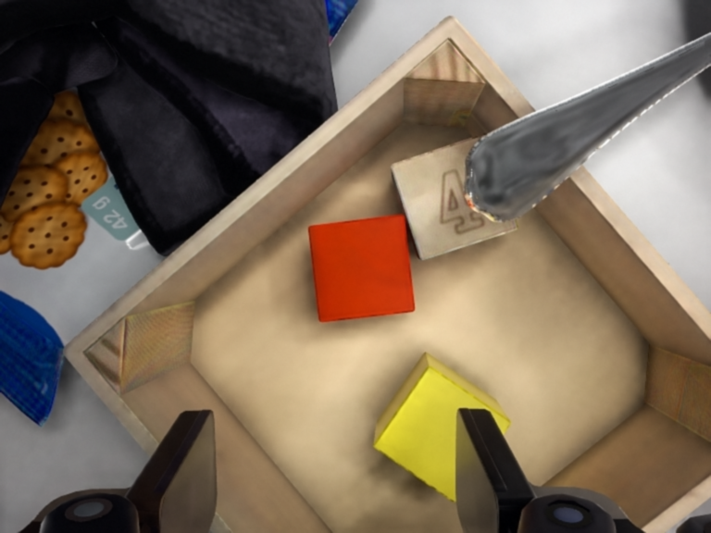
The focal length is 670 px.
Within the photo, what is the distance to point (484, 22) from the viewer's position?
0.224m

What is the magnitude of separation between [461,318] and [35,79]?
148 mm

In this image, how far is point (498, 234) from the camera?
193 mm

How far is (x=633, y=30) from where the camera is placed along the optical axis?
220mm

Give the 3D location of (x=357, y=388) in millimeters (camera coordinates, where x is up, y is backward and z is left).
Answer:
(-41, -226, -1)

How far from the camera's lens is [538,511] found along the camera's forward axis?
3.44 inches

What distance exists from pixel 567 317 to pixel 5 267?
0.181 metres

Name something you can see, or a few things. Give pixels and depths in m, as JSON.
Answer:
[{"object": "red block", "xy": [379, 264], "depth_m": 0.196}, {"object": "metal spoon", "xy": [563, 134], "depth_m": 0.153}]

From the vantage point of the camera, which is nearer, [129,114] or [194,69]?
[194,69]

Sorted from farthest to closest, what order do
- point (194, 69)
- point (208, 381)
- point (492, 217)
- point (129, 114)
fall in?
point (208, 381)
point (129, 114)
point (194, 69)
point (492, 217)

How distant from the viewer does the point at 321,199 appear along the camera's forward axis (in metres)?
0.225

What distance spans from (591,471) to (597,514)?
13.1 cm

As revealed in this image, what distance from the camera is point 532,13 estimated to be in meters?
0.223

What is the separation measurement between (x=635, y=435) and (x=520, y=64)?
124 millimetres

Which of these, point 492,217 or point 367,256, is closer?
point 492,217

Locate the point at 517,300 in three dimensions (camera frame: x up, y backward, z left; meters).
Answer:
(-0.011, -0.221, -0.053)

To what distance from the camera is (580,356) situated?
0.723 ft

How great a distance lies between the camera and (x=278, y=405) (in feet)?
0.747
